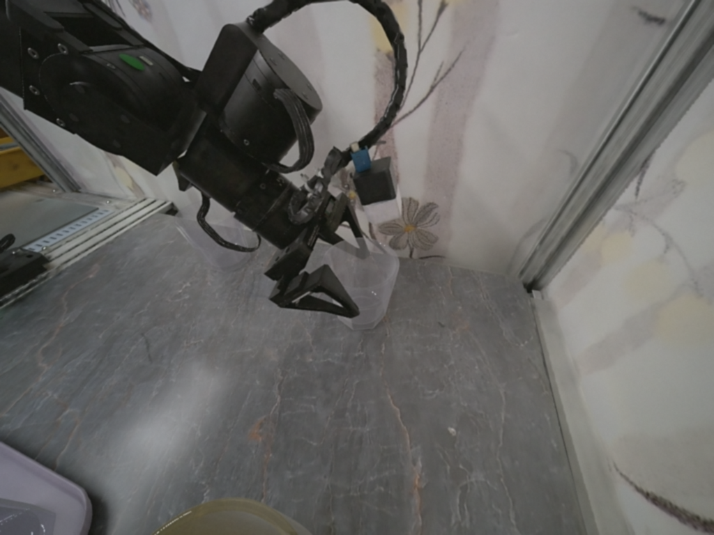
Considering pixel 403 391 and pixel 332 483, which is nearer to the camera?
pixel 332 483

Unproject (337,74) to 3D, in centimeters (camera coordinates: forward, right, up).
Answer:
(29.9, -2.4, 23.8)

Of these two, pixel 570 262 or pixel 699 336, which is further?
pixel 570 262

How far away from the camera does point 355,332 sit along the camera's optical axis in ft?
1.00

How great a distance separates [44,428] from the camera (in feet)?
0.78

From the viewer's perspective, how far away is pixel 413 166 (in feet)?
1.14

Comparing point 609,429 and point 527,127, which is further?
point 527,127

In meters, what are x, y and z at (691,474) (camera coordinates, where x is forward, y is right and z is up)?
(0.167, 0.230, -0.142)

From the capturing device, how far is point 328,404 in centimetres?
24.7

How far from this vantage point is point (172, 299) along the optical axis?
13.70 inches

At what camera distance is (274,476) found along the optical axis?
20.7 centimetres

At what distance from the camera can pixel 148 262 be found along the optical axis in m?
0.41

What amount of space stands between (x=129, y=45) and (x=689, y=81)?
1.430 ft

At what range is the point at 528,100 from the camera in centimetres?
26.2

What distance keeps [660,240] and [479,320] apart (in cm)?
17.6

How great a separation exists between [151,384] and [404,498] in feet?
0.91

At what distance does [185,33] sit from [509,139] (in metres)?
0.43
